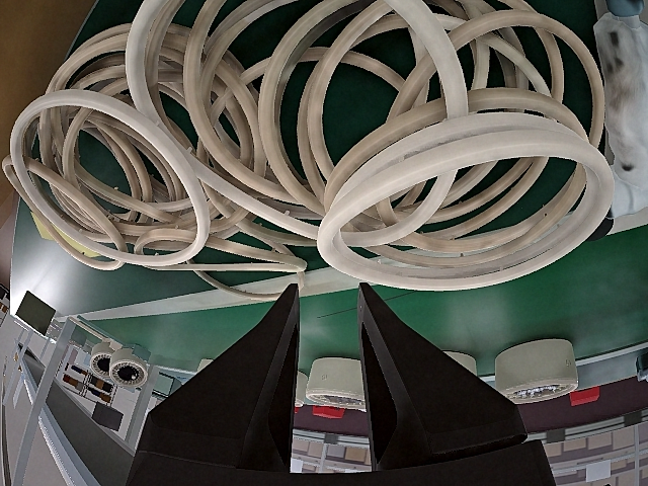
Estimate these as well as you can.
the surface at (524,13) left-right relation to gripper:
right
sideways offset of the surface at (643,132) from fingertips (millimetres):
right 171
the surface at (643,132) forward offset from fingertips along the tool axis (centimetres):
2.7
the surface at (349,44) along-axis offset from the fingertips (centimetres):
4.3
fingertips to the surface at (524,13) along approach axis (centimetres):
2.5
